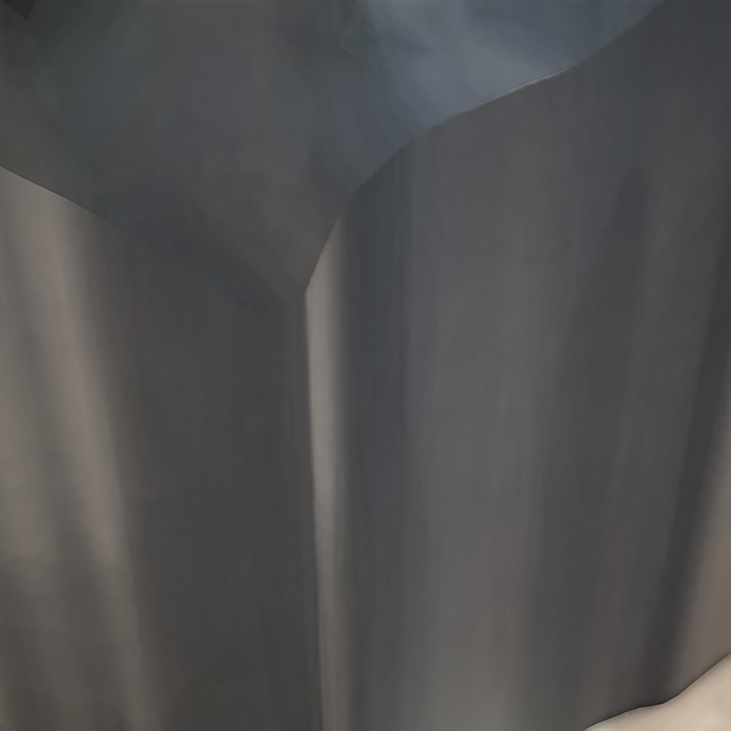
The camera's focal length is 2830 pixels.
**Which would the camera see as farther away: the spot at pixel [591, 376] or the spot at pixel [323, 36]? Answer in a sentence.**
Looking at the spot at pixel [591, 376] and the spot at pixel [323, 36], the one further back is the spot at pixel [591, 376].

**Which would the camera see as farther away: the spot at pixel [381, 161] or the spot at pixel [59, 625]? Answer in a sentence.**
Looking at the spot at pixel [381, 161] and the spot at pixel [59, 625], the one further back is the spot at pixel [59, 625].

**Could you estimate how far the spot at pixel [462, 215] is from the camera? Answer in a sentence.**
The camera is separated from the spot at pixel [462, 215] by 49.4 centimeters.

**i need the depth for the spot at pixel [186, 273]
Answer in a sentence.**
The spot at pixel [186, 273] appears at a camera distance of 50.3 centimeters.

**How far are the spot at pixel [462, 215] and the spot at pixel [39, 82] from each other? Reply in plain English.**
Straight-line distance, the spot at pixel [462, 215] to the spot at pixel [39, 82]: 7.7 centimeters.

